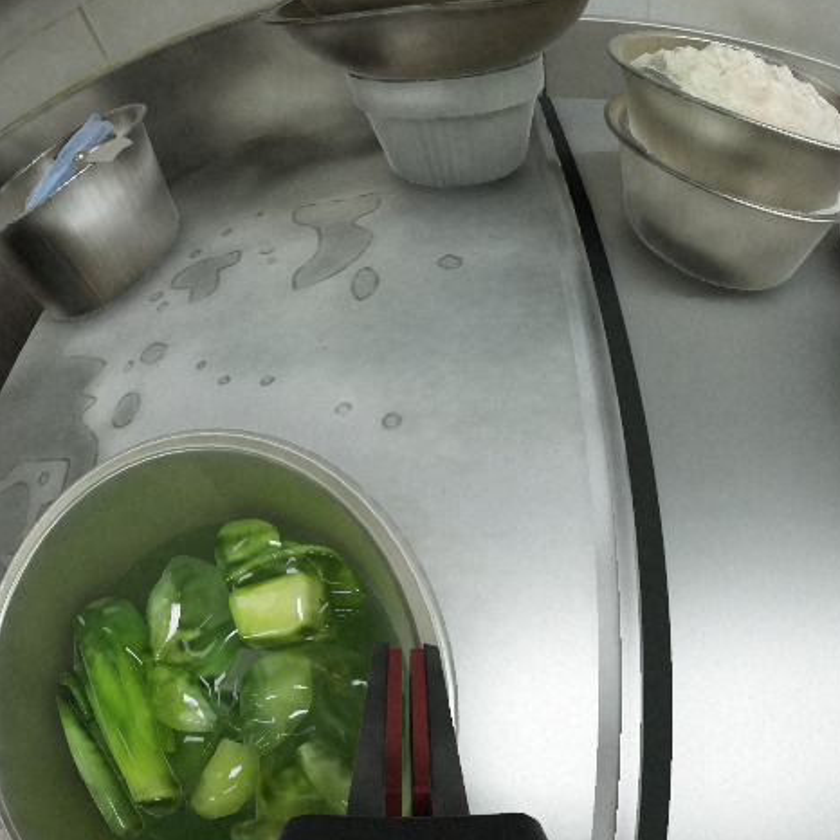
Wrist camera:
Prompt: Quick sanity check: is the dark metal bowl at column 426, row 45 closer than 9.7 inches to the end effector tips? Format: JSON
Response: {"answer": false}

Prompt: Which is nearer the fingertip pads, the metal bowl at column 685, row 204 or the white tub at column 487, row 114? Format: JSON
Response: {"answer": "metal bowl"}

